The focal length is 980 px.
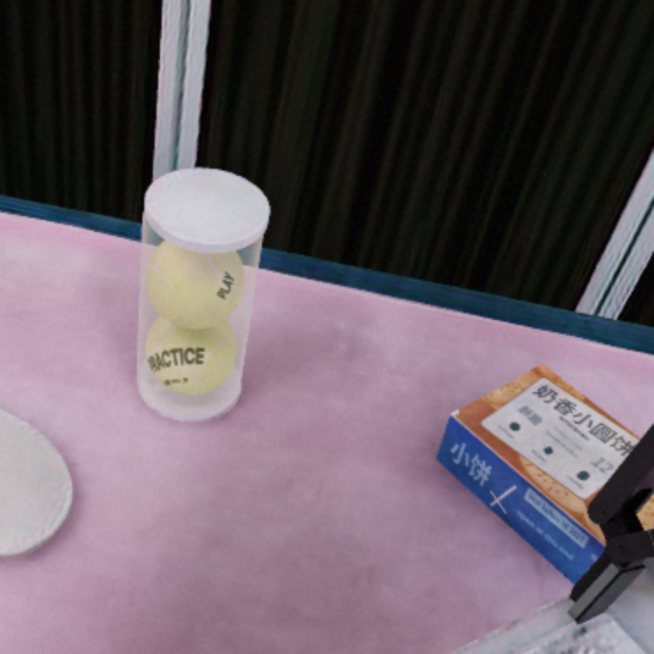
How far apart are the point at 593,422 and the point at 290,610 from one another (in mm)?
249

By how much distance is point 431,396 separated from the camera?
0.75 m

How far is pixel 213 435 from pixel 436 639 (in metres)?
0.21

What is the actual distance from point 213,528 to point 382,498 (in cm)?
12.0

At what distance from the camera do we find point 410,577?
62.6 cm

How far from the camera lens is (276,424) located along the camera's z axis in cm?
70.3

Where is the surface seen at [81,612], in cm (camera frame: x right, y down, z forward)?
(-14.6, 17.1, 56.4)

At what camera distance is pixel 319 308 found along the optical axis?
0.80 metres

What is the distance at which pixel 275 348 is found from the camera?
0.76 m

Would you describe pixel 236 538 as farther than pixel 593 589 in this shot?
Yes

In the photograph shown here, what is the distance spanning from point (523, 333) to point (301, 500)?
264mm

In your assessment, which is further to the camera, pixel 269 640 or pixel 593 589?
pixel 269 640

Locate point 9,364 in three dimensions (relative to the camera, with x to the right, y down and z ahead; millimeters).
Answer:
(-233, 27, 701)

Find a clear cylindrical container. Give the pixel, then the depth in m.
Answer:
(196, 385), 0.665 m

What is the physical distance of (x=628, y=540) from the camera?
45.3 centimetres

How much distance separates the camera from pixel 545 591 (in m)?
0.64

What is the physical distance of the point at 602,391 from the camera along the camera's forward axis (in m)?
0.79
